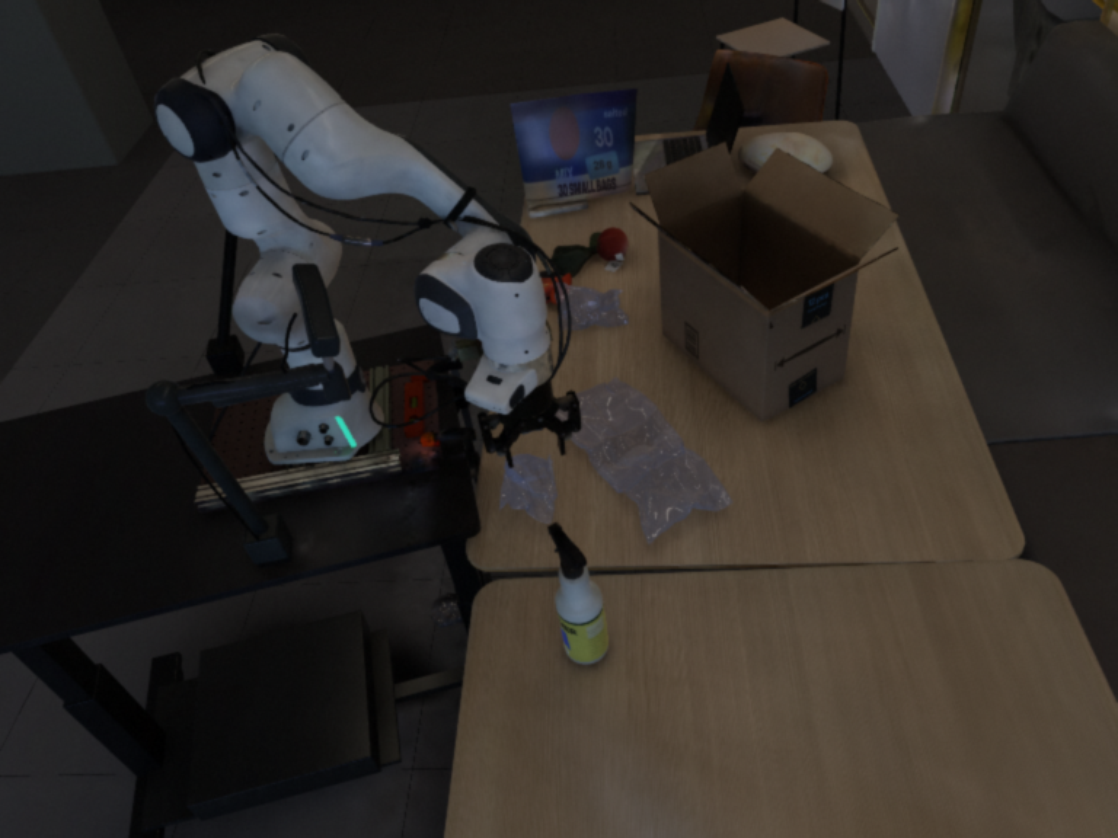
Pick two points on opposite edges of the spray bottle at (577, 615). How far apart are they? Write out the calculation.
Physical size ≈ 6.5 cm
Edge pixels: (559, 619), (603, 611)
Apparent size = √((603 − 559)² + (619 − 611)²) = 45 px
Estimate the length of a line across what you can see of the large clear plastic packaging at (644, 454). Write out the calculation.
Physical size ≈ 15.8 cm
Edge pixels: (608, 481), (676, 432)
Apparent size = √((676 − 608)² + (481 − 432)²) = 84 px
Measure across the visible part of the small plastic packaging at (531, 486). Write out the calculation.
Physical size ≈ 9.5 cm
Edge pixels: (502, 482), (555, 490)
Apparent size = √((555 − 502)² + (490 − 482)²) = 54 px
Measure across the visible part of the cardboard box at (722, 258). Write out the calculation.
Physical size ≈ 44.9 cm
Edge pixels: (634, 210), (849, 328)
Apparent size = √((849 − 634)² + (328 − 210)²) = 245 px
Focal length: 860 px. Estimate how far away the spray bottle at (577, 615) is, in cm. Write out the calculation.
Distance = focal length × physical size / apparent size = 860 × 6.5 / 45 = 124.2 cm
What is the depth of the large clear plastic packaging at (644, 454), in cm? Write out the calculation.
Distance = focal length × physical size / apparent size = 860 × 15.8 / 84 = 161.8 cm
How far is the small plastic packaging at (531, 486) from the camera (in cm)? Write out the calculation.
Distance = focal length × physical size / apparent size = 860 × 9.5 / 54 = 151.3 cm
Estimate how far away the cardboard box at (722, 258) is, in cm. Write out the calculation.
Distance = focal length × physical size / apparent size = 860 × 44.9 / 245 = 157.6 cm
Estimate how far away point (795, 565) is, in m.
1.39
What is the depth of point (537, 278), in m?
1.03
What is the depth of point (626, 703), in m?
1.25
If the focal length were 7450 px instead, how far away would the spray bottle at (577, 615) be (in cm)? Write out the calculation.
Distance = focal length × physical size / apparent size = 7450 × 6.5 / 45 = 1076.1 cm
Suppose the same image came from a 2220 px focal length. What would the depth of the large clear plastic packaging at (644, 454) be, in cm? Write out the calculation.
Distance = focal length × physical size / apparent size = 2220 × 15.8 / 84 = 417.6 cm
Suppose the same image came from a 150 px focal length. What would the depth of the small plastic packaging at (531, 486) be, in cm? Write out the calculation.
Distance = focal length × physical size / apparent size = 150 × 9.5 / 54 = 26.4 cm
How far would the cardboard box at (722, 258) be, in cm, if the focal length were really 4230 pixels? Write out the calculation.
Distance = focal length × physical size / apparent size = 4230 × 44.9 / 245 = 775.2 cm
